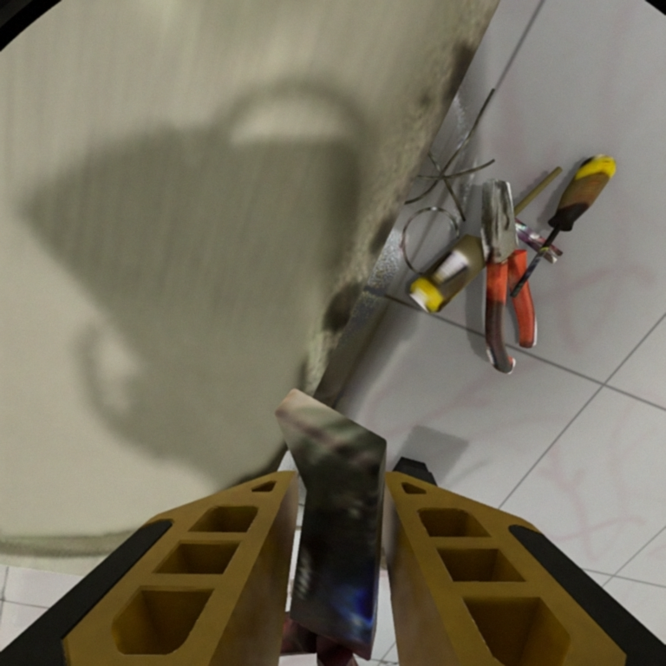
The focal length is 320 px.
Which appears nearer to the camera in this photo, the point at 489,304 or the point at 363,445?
the point at 363,445

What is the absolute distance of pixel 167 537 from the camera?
5.9 centimetres

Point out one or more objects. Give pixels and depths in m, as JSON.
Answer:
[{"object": "yellow handled screwdriver", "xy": [585, 174], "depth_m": 0.288}, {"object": "orange handled pliers", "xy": [506, 244], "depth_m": 0.288}, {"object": "red handled pliers", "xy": [355, 494], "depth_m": 0.065}]

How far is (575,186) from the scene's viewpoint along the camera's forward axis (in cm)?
29.1

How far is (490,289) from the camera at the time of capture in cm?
29.9

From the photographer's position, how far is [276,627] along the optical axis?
0.224 feet

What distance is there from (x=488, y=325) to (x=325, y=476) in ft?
0.961

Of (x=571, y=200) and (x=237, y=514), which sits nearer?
(x=237, y=514)

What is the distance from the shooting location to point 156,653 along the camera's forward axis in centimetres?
5.1

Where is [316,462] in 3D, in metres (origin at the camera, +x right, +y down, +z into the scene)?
(-0.003, 0.026, 0.065)

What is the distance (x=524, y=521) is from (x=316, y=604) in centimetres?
6.3

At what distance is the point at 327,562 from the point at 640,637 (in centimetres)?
5.9

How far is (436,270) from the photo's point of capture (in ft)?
1.006

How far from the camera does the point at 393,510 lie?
73 mm

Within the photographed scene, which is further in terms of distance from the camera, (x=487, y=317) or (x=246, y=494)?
(x=487, y=317)

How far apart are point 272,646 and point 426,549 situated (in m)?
0.040

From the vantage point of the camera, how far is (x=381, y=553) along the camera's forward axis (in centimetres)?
44.9

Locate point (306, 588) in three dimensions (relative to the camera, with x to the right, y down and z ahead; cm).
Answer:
(-0.7, 7.0, 8.8)
